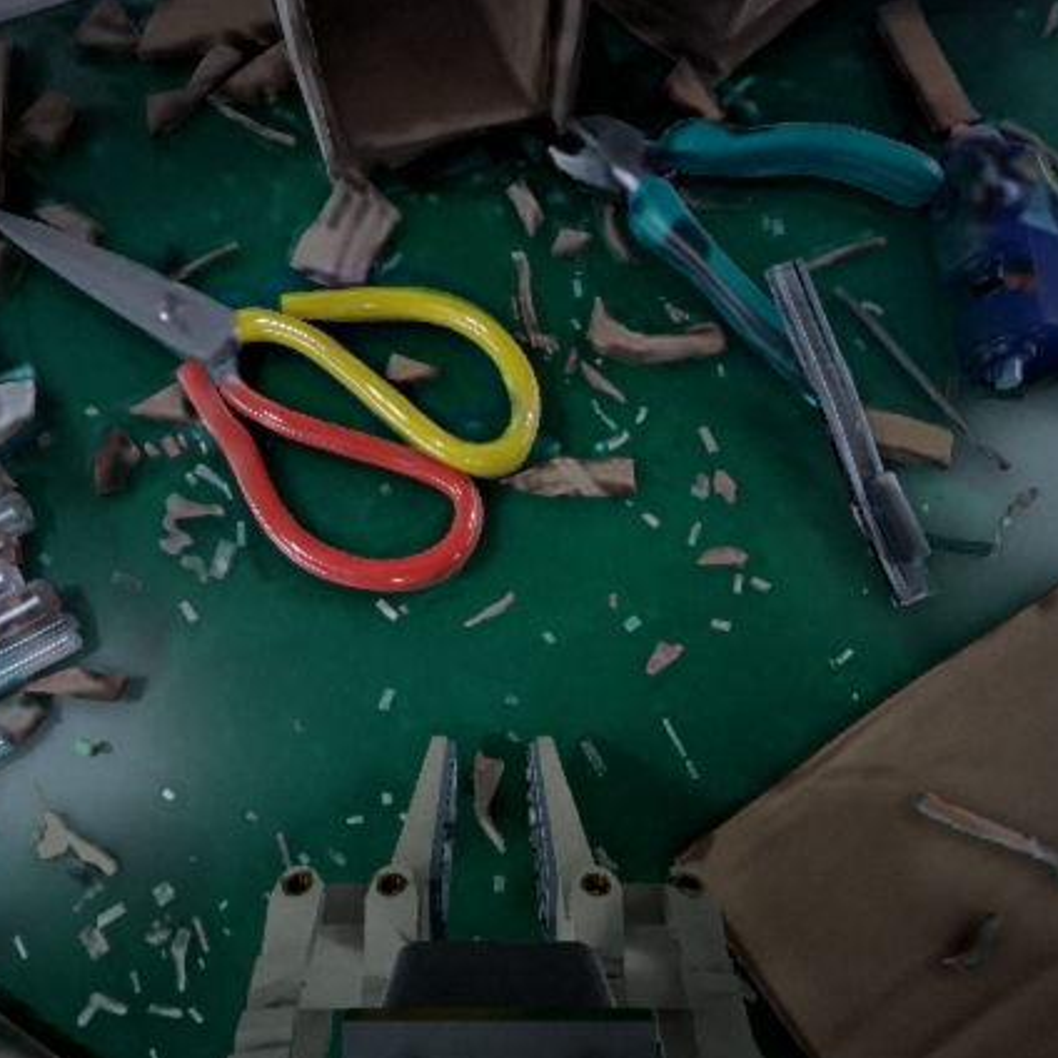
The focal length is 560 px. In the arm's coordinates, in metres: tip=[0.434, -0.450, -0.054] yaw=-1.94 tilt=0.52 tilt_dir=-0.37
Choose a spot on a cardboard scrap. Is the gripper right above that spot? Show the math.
Cardboard scrap: pixel (485, 789)
Where the gripper would land: (491, 766)
Error right in the picture ≈ -0.002 m
Error up in the picture ≈ -0.007 m
Picture right, in the arm's axes = (cos(yaw), sin(yaw)) = (cos(-1.94), sin(-1.94)) = (-0.361, -0.933)
Picture up, in the arm's axes = (-sin(yaw), cos(yaw)) = (0.933, -0.361)
Move = error right × picture right + error up × picture up = -0.002 × (-0.361, -0.933) + (-0.007) × (0.933, -0.361) = (-0.006, 0.004) m
Target = tip + move = (0.434, -0.450) + (-0.006, 0.004) = (0.428, -0.446) m
Distance to move = √((-0.006)² + 0.004²) = 0.007 m
Lined up (within 0.02 m)? 0.007 < 0.02, so yes
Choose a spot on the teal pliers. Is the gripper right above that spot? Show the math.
Teal pliers: pixel (832, 148)
Where the gripper would land: (491, 766)
Error right in the picture ≈ 0.137 m
Error up in the picture ≈ 0.241 m
Picture right, in the arm's axes = (cos(yaw), sin(yaw)) = (cos(-1.94), sin(-1.94)) = (-0.361, -0.933)
Picture up, in the arm's axes = (-sin(yaw), cos(yaw)) = (0.933, -0.361)
Move = error right × picture right + error up × picture up = 0.137 × (-0.361, -0.933) + 0.241 × (0.933, -0.361) = (0.175, -0.215) m
Target = tip + move = (0.434, -0.450) + (0.175, -0.215) = (0.609, -0.665) m
Distance to move = √(0.175² + (-0.215)²) = 0.277 m
Lined up (within 0.02 m)? 0.277 ≥ 0.02, so no
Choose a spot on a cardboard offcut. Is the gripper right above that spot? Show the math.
Cardboard offcut: pixel (240, 88)
Where the gripper would land: (491, 766)
Error right in the picture ≈ -0.111 m
Error up in the picture ≈ 0.286 m
Picture right, in the arm's axes = (cos(yaw), sin(yaw)) = (cos(-1.94), sin(-1.94)) = (-0.361, -0.933)
Picture up, in the arm's axes = (-sin(yaw), cos(yaw)) = (0.933, -0.361)
Move = error right × picture right + error up × picture up = -0.111 × (-0.361, -0.933) + 0.286 × (0.933, -0.361) = (0.307, 0.000) m
Target = tip + move = (0.434, -0.450) + (0.307, 0.000) = (0.741, -0.450) m
Distance to move = √(0.307² + 0.000²) = 0.307 m
Lined up (within 0.02 m)? 0.307 ≥ 0.02, so no
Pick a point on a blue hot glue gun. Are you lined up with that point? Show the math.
Blue hot glue gun: pixel (981, 238)
Where the gripper would land: (491, 766)
Error right in the picture ≈ 0.183 m
Error up in the picture ≈ 0.191 m
Picture right, in the arm's axes = (cos(yaw), sin(yaw)) = (cos(-1.94), sin(-1.94)) = (-0.361, -0.933)
Picture up, in the arm's axes = (-sin(yaw), cos(yaw)) = (0.933, -0.361)
Move = error right × picture right + error up × picture up = 0.183 × (-0.361, -0.933) + 0.191 × (0.933, -0.361) = (0.112, -0.240) m
Target = tip + move = (0.434, -0.450) + (0.112, -0.240) = (0.546, -0.690) m
Distance to move = √(0.112² + (-0.240)²) = 0.265 m
Lined up (within 0.02 m)? 0.265 ≥ 0.02, so no
